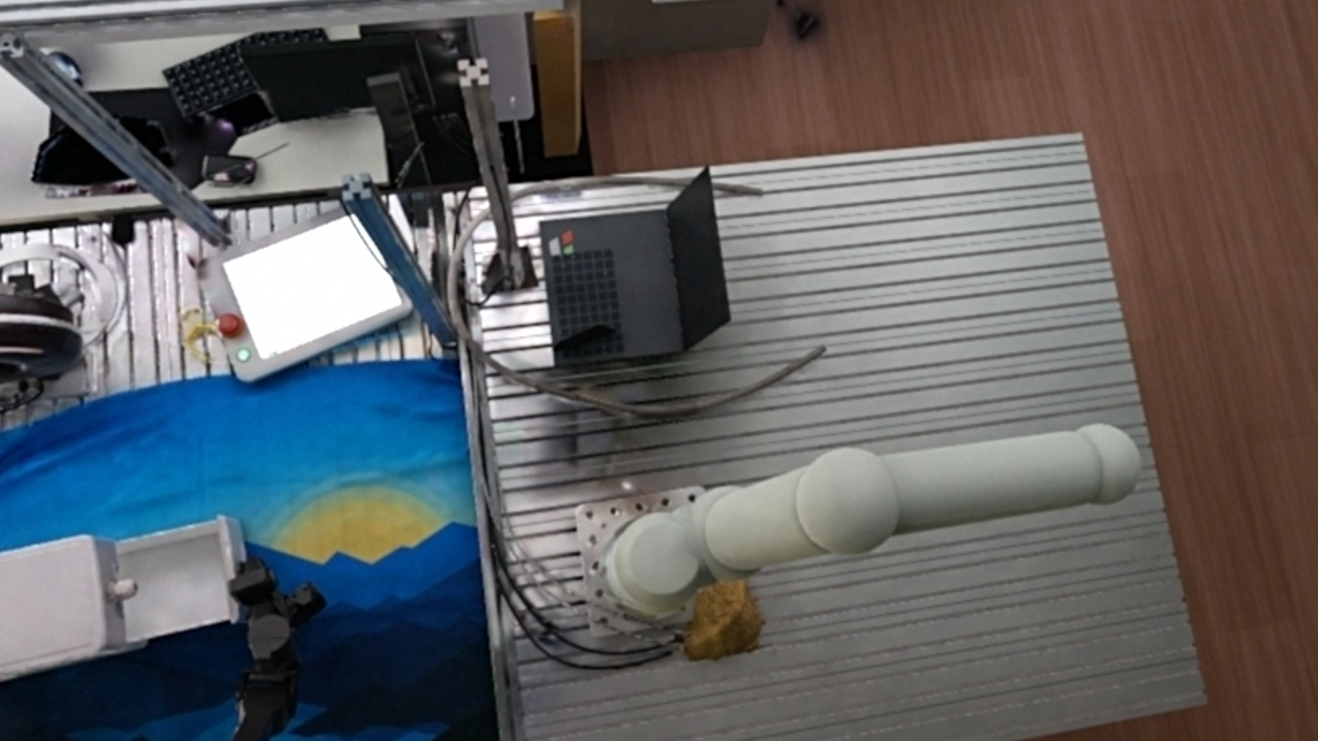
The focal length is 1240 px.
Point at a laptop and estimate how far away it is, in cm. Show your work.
Position in the image: (631, 316)
Edges: (623, 212), (644, 357)
Span in pixels = √((644 - 623)² + (357 - 212)²) = 147 px
True span ≈ 26.6 cm
Depth = focal length · true span / span in pixels = 1240 · 26.6 / 147 = 224.4 cm
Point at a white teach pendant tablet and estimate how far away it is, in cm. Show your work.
Position in the image: (311, 277)
Edges: (279, 229), (328, 350)
Span in pixels = √((328 - 279)² + (350 - 229)²) = 131 px
True span ≈ 23.0 cm
Depth = focal length · true span / span in pixels = 1240 · 23.0 / 131 = 217.7 cm
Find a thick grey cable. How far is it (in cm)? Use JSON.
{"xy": [495, 364], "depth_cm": 210.7}
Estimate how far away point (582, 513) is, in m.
2.071
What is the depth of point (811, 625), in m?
2.099
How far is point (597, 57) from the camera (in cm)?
316.6
